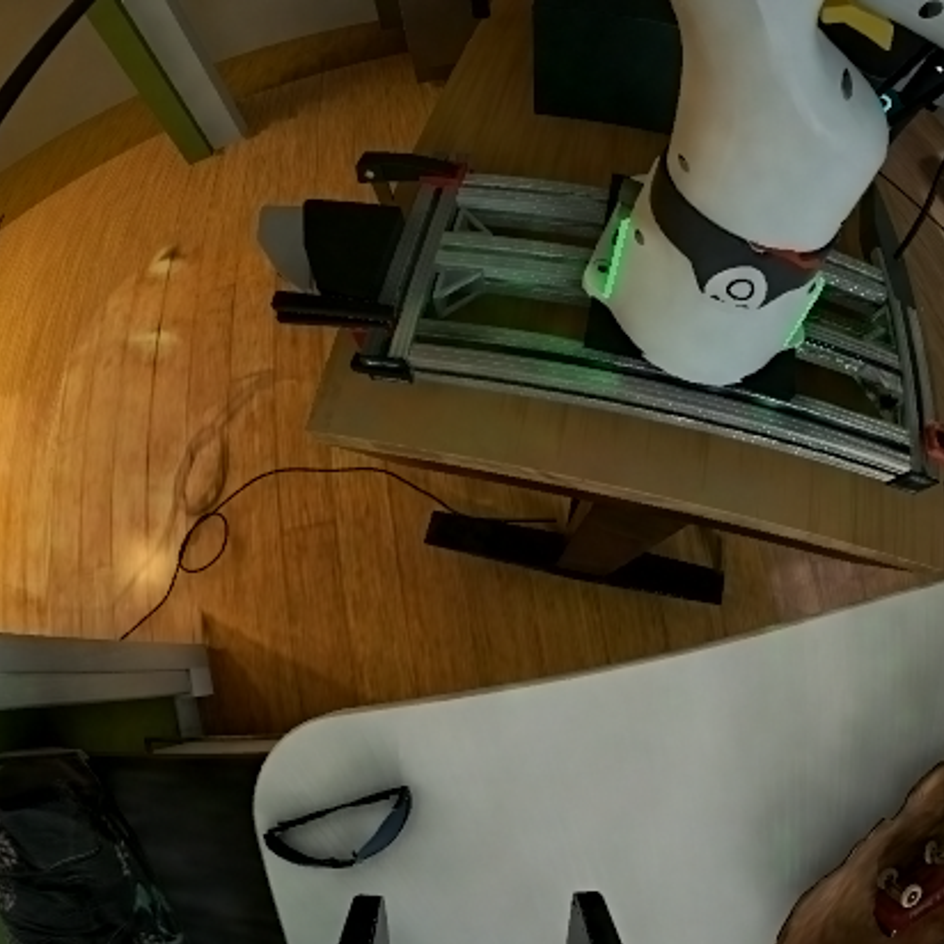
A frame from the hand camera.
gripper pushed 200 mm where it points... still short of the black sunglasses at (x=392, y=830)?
yes
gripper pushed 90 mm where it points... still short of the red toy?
yes
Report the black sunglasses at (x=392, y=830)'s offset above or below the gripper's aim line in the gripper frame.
down 123 mm
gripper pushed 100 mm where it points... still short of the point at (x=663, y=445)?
yes
